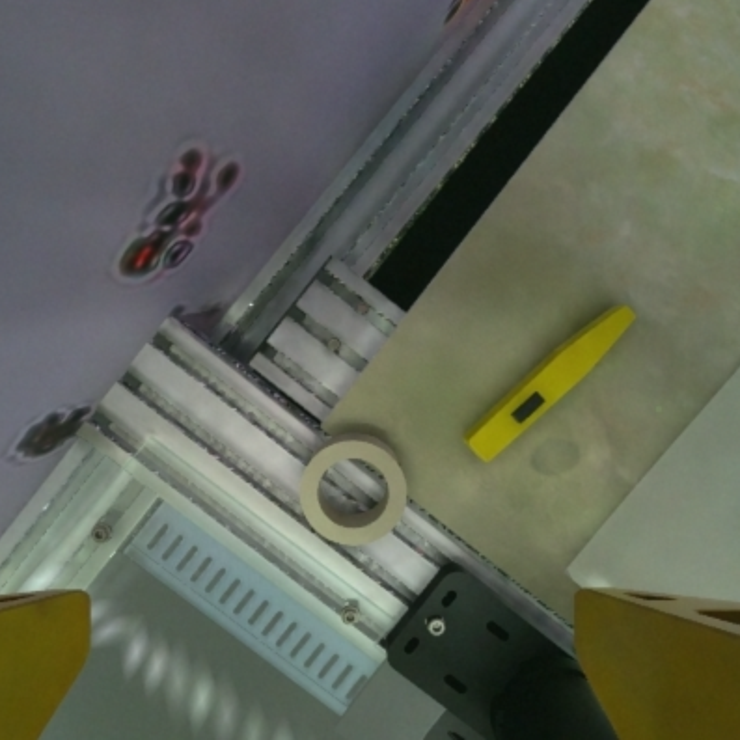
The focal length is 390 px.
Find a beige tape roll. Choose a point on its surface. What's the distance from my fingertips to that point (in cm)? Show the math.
Where the fingertips would meet: pixel (335, 619), depth: about 7.6 cm
Beige tape roll: pixel (381, 515), depth: about 21.7 cm
Ahead = object depth - fingertip depth = 21.7 - 7.6 = 14.1 cm
Right of the fingertips: about 1.8 cm
Down from the fingertips: about 3.3 cm
Distance = sqrt(ahead^2 + right^2 + down^2) = sqrt(14.1^2 + 1.8^2 + 3.3^2) = 14.6 cm
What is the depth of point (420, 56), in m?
0.286
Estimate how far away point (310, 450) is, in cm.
23.6
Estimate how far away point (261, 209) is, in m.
0.240
